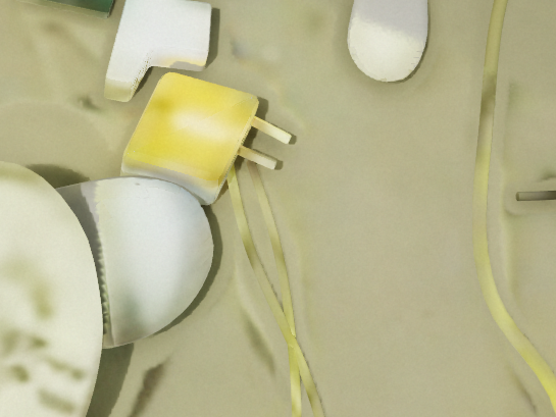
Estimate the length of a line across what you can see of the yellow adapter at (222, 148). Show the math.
Real size ≈ 7.1 cm
Opposite edges: (139, 118), (275, 167)
Apparent size = √((275 - 139)² + (167 - 118)²) = 145 px
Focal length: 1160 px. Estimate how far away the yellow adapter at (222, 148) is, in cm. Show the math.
Distance from the camera = focal length · real size / apparent size = 1160 · 7.1 / 145 = 56.8 cm
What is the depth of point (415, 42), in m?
0.623
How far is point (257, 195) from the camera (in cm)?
58.3
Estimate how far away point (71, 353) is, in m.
0.485
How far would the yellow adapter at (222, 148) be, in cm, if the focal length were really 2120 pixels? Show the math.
Distance from the camera = focal length · real size / apparent size = 2120 · 7.1 / 145 = 103.8 cm
